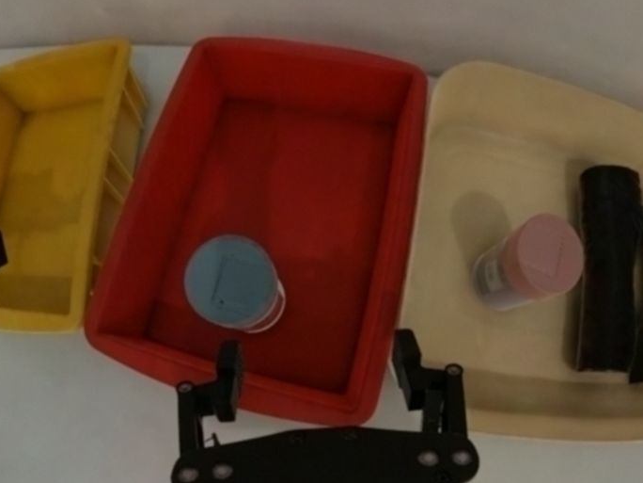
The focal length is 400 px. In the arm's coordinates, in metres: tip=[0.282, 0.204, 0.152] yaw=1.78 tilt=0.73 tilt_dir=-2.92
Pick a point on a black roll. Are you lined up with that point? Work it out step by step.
Black roll: at (612, 349)
Spot straight below the gripper: (318, 355)
Gap right in the picture ≈ 0.213 m
Gap up in the picture ≈ -0.029 m
Picture right, in the arm's axes = (cos(yaw), sin(yaw)) = (cos(1.78), sin(1.78)) = (-0.208, 0.978)
Picture up, in the arm's axes = (-sin(yaw), cos(yaw)) = (-0.978, -0.208)
Move = gap right * picture right + gap up * picture up = 0.213 * (-0.208, 0.978) + (-0.029) * (-0.978, -0.208) = (-0.016, 0.214) m
Goal = tip + move = (0.282, 0.204) + (-0.016, 0.214) = (0.266, 0.418) m
Length of the move = sqrt((-0.016)^2 + 0.214^2) = 0.215 m
Lined up (within 0.02 m)? 0.215 >= 0.02, so no
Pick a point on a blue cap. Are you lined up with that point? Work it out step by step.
Blue cap: at (233, 277)
Spot straight below the gripper: (318, 355)
Gap right in the picture ≈ -0.043 m
Gap up in the picture ≈ 0.044 m
Picture right, in the arm's axes = (cos(yaw), sin(yaw)) = (cos(1.78), sin(1.78)) = (-0.208, 0.978)
Picture up, in the arm's axes = (-sin(yaw), cos(yaw)) = (-0.978, -0.208)
Move = gap right * picture right + gap up * picture up = -0.043 * (-0.208, 0.978) + 0.044 * (-0.978, -0.208) = (-0.034, -0.051) m
Goal = tip + move = (0.282, 0.204) + (-0.034, -0.051) = (0.248, 0.153) m
Length of the move = sqrt((-0.034)^2 + (-0.051)^2) = 0.061 m
Lined up (within 0.02 m)? 0.061 >= 0.02, so no
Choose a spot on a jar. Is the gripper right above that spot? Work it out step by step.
Jar: at (494, 280)
Spot straight below the gripper: (318, 355)
Gap right in the picture ≈ 0.120 m
Gap up in the picture ≈ 0.036 m
Picture right, in the arm's axes = (cos(yaw), sin(yaw)) = (cos(1.78), sin(1.78)) = (-0.208, 0.978)
Picture up, in the arm's axes = (-sin(yaw), cos(yaw)) = (-0.978, -0.208)
Move = gap right * picture right + gap up * picture up = 0.120 * (-0.208, 0.978) + 0.036 * (-0.978, -0.208) = (-0.060, 0.110) m
Goal = tip + move = (0.282, 0.204) + (-0.060, 0.110) = (0.222, 0.314) m
Length of the move = sqrt((-0.060)^2 + 0.110^2) = 0.125 m
Lined up (within 0.02 m)? 0.125 >= 0.02, so no
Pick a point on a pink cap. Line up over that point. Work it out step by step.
Pink cap: at (548, 272)
Spot straight below the gripper: (318, 355)
Gap right in the picture ≈ 0.138 m
Gap up in the picture ≈ 0.030 m
Picture right, in the arm's axes = (cos(yaw), sin(yaw)) = (cos(1.78), sin(1.78)) = (-0.208, 0.978)
Picture up, in the arm's axes = (-sin(yaw), cos(yaw)) = (-0.978, -0.208)
Move = gap right * picture right + gap up * picture up = 0.138 * (-0.208, 0.978) + 0.030 * (-0.978, -0.208) = (-0.058, 0.129) m
Goal = tip + move = (0.282, 0.204) + (-0.058, 0.129) = (0.224, 0.333) m
Length of the move = sqrt((-0.058)^2 + 0.129^2) = 0.141 m
Lined up before the move (within 0.02 m)? 0.141 >= 0.02, so no
